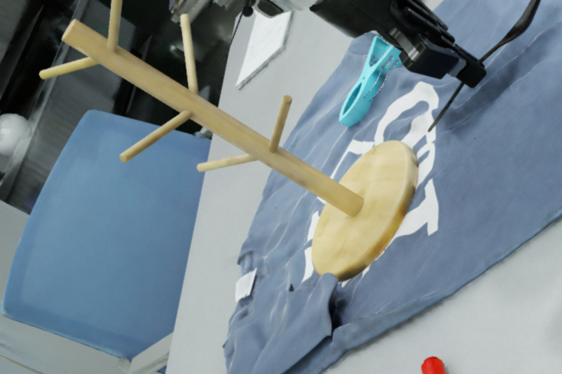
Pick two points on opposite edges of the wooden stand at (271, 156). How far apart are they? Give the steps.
Real size ≈ 35.7 cm
Endpoints: (63, 33), (396, 231)
Apparent size = √((396 - 63)² + (231 - 33)²) = 387 px
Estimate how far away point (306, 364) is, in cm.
102.6
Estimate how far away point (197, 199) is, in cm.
188.6
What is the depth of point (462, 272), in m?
0.88
